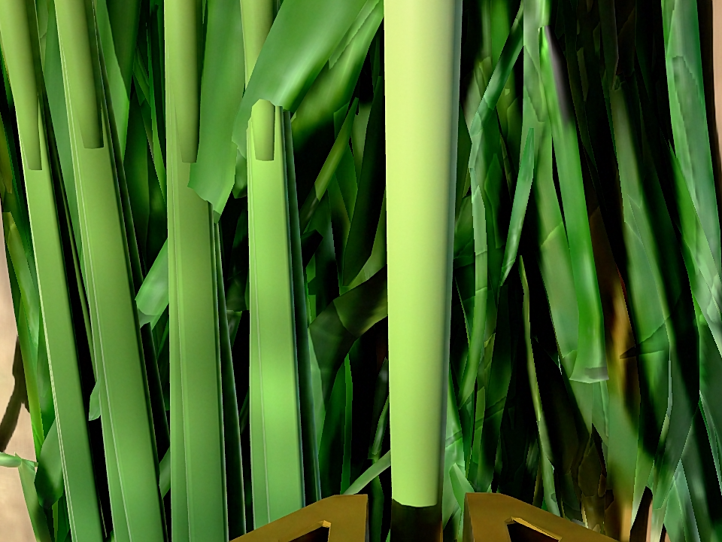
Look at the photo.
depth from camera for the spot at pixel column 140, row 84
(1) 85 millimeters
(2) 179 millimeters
(2) 179 millimeters

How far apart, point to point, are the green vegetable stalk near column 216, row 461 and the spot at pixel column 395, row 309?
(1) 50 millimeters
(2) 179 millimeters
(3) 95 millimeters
(3) 95 millimeters

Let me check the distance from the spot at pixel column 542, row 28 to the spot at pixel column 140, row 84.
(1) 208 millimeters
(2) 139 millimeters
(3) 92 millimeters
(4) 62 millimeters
(3) 92 millimeters

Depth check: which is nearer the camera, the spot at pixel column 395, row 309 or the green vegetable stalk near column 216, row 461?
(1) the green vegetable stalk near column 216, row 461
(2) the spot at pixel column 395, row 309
(2) the spot at pixel column 395, row 309

